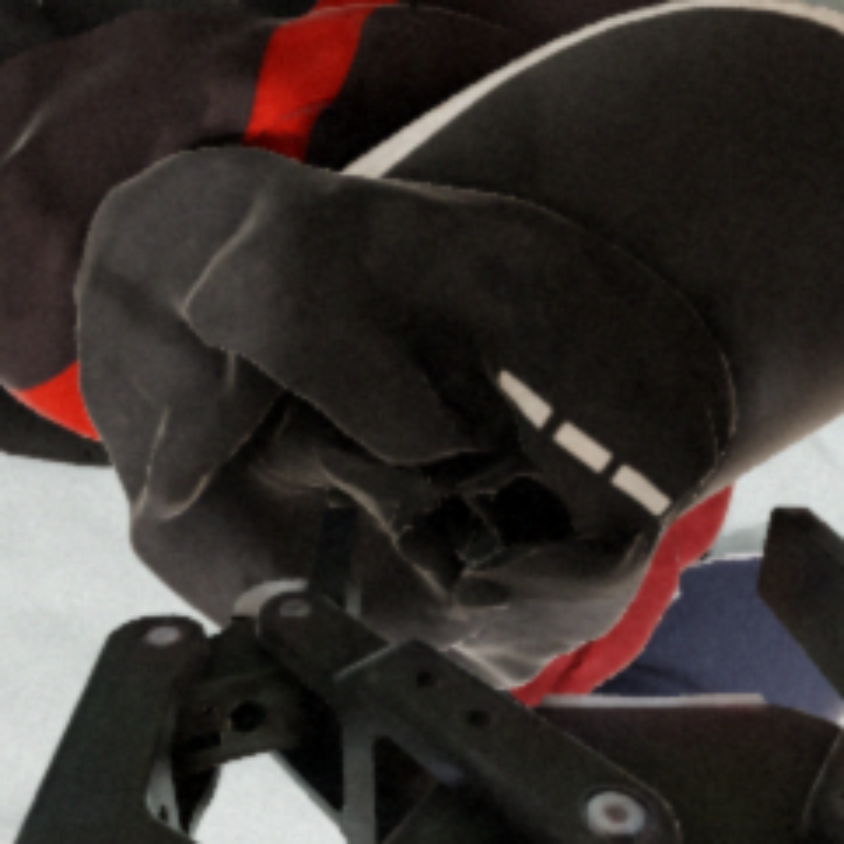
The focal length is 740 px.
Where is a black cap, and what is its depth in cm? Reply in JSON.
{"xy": [782, 148], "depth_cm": 15.0}
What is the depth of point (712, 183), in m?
0.149
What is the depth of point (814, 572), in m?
0.138
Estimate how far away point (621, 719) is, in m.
0.094
